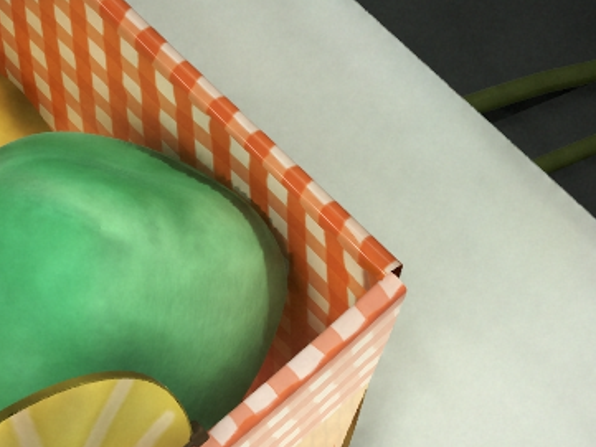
<question>Which is further off, the point at (474, 15) or the point at (426, 327)?</question>
<answer>point at (474, 15)</answer>
<question>the point at (515, 61) or the point at (149, 145) nearer to camera</question>
<answer>point at (149, 145)</answer>
<question>depth from camera for the point at (406, 282)
Measure in mm. Just the number.</question>
<answer>665</answer>
<question>please estimate depth for the point at (474, 327)
Measure in mm. Just the number.</question>
<answer>658</answer>
<question>What depth would a depth sensor at the camera report for the point at (324, 197) in mm? Just the number.</question>
<answer>563</answer>
<question>How far do you reckon the point at (149, 145) is from the point at (426, 327) in mm? Just the number.</question>
<answer>83</answer>
